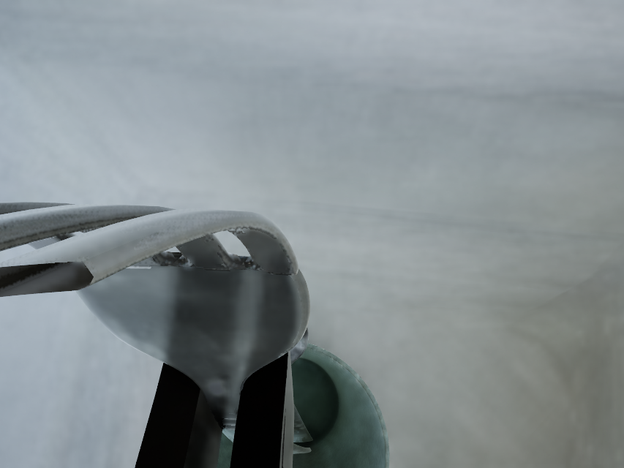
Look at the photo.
From where the camera sits, does the fork at pixel (265, 293) lie nearer than the spot at pixel (539, 182)? Reply YES or NO.
YES
I need to know which is nearer the camera, the spot at pixel (534, 292) or the spot at pixel (139, 101).
the spot at pixel (139, 101)
How do the spot at pixel (39, 20) and the spot at pixel (318, 415) compare, which is closer to the camera?
the spot at pixel (39, 20)
Is the spot at pixel (211, 31) nearer to the camera than the spot at pixel (236, 453), or the other way round?
the spot at pixel (236, 453)
Now find how far the fork at pixel (265, 293) is from the spot at pixel (539, 182).
~213 millimetres
